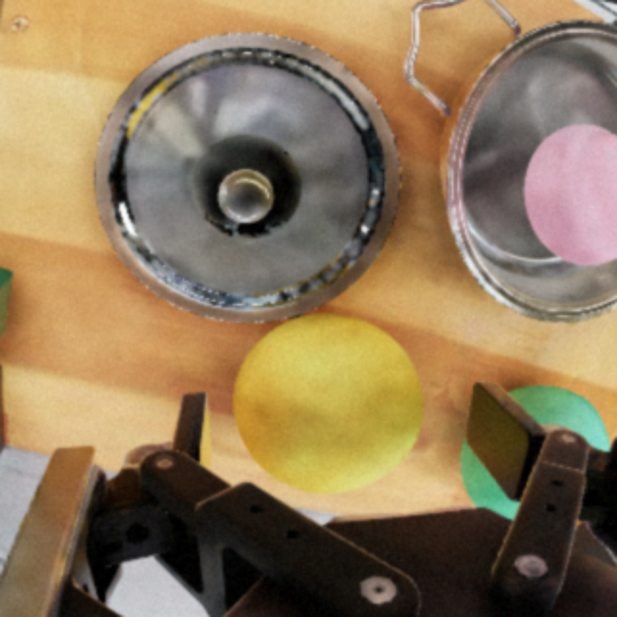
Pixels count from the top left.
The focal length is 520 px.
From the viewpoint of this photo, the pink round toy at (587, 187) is 11 centimetres away.
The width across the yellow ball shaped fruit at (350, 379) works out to 6 centimetres.
